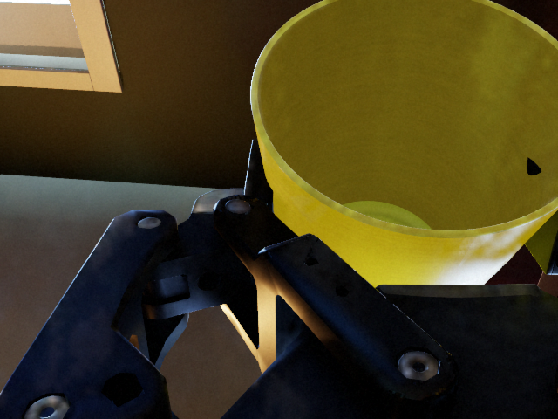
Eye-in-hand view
<question>Estimate how far the point at <318, 229> lies from the point at <52, 234> in the physical scene. Report lengths in mm.</question>
<answer>2016</answer>
<question>How far back from the lens is the point at <221, 259> (mm)?</question>
<answer>119</answer>
<question>Say whether the point at <304, 284> sits closer to the lens than the point at <318, 229> does.</question>
<answer>Yes</answer>
<question>For this image, is the point at <146, 229> less than 180 millimetres away from the camera?</question>
<answer>Yes</answer>
<question>Guess how far the point at <52, 234> is from the lens. Report lengths in mm.</question>
<answer>1967</answer>
